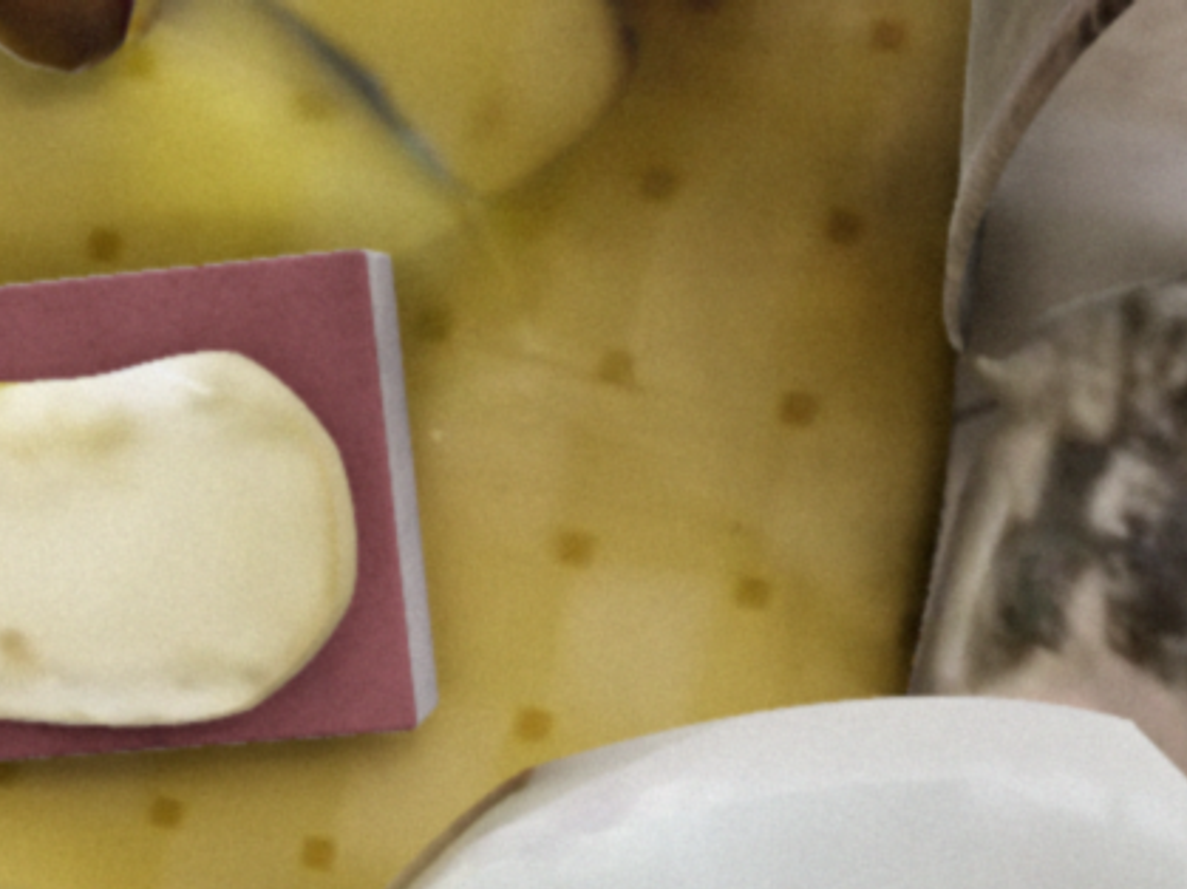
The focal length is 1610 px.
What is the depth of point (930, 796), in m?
0.081
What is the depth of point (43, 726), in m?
0.194
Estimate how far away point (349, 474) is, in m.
0.188
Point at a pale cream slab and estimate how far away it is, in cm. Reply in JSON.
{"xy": [131, 564], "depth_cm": 18.7}
